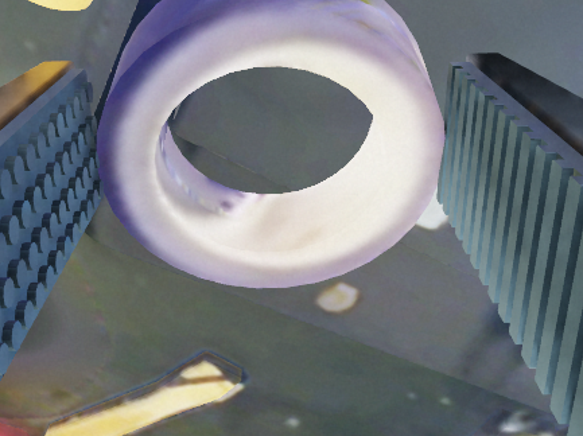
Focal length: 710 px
Along the tool axis, the wooden spatula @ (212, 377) sits beyond the tool tip by 0.130 metres.
The wooden spatula lies to the gripper's left.
In the wrist camera frame, the gripper points at the wooden spatula by going down.
